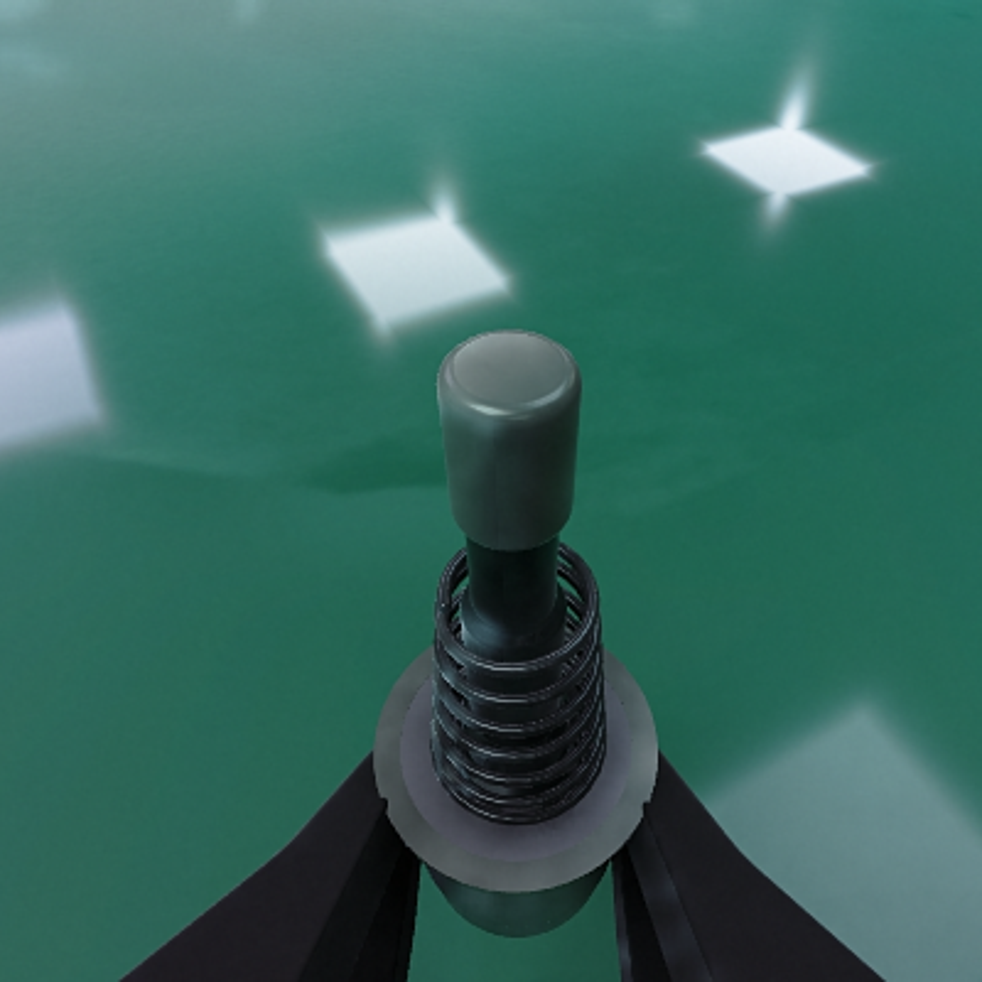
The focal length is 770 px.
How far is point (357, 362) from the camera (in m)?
0.277
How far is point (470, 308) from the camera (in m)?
0.300
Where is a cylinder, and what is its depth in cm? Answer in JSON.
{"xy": [531, 477], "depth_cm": 4.7}
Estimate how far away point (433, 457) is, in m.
0.245
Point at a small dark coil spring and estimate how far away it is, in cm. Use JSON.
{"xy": [448, 774], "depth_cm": 7.7}
